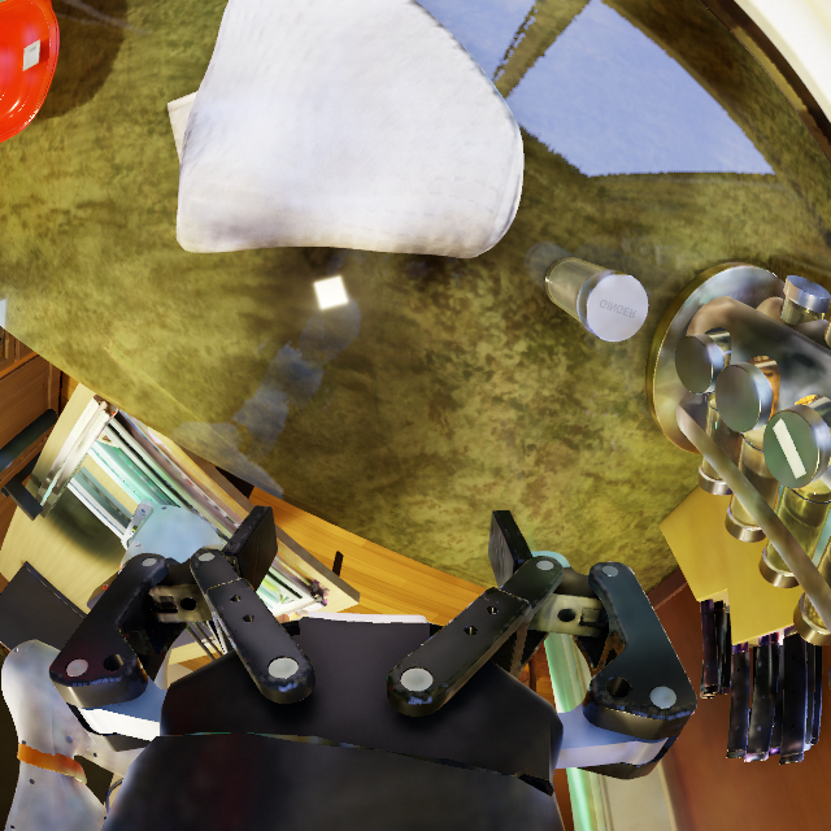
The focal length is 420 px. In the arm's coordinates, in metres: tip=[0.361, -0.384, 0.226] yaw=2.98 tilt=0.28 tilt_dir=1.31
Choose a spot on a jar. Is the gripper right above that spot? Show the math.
Jar: pixel (805, 303)
Going straight down, the gripper lands at: (406, 349)
Offset right in the picture ≈ 0.313 m
Offset up in the picture ≈ 0.088 m
Picture right, in the arm's axes = (cos(yaw), sin(yaw)) = (cos(2.98), sin(2.98)) = (-0.987, 0.161)
Picture up, in the arm's axes = (-sin(yaw), cos(yaw)) = (-0.161, -0.987)
Move = offset right × picture right + offset up × picture up = 0.313 × (-0.987, 0.161) + 0.088 × (-0.161, -0.987) = (-0.323, -0.036) m
Target = tip + move = (0.361, -0.384) + (-0.323, -0.036) = (0.038, -0.420) m
Length of the move = √((-0.323)² + (-0.036)²) = 0.325 m
Lined up (within 0.02 m)? 0.325 ≥ 0.02, so no
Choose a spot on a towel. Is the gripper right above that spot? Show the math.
Towel: pixel (262, 126)
Going straight down, the gripper lands at: (406, 349)
Offset right in the picture ≈ -0.082 m
Offset up in the picture ≈ 0.173 m
Picture right, in the arm's axes = (cos(yaw), sin(yaw)) = (cos(2.98), sin(2.98)) = (-0.987, 0.161)
Picture up, in the arm's axes = (-sin(yaw), cos(yaw)) = (-0.161, -0.987)
Move = offset right × picture right + offset up × picture up = -0.082 × (-0.987, 0.161) + 0.173 × (-0.161, -0.987) = (0.053, -0.184) m
Target = tip + move = (0.361, -0.384) + (0.053, -0.184) = (0.414, -0.568) m
Length of the move = √(0.053² + (-0.184)²) = 0.191 m
Lined up (within 0.02 m)? 0.191 ≥ 0.02, so no
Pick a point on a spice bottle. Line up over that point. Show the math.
Spice bottle: pixel (557, 282)
Going straight down, the gripper lands at: (406, 349)
Offset right in the picture ≈ 0.110 m
Offset up in the picture ≈ 0.066 m
Picture right, in the arm's axes = (cos(yaw), sin(yaw)) = (cos(2.98), sin(2.98)) = (-0.987, 0.161)
Picture up, in the arm's axes = (-sin(yaw), cos(yaw)) = (-0.161, -0.987)
Move = offset right × picture right + offset up × picture up = 0.110 × (-0.987, 0.161) + 0.066 × (-0.161, -0.987) = (-0.119, -0.047) m
Target = tip + move = (0.361, -0.384) + (-0.119, -0.047) = (0.242, -0.431) m
Length of the move = √((-0.119)² + (-0.047)²) = 0.128 m
Lined up before moving (within 0.02 m)? 0.128 ≥ 0.02, so no
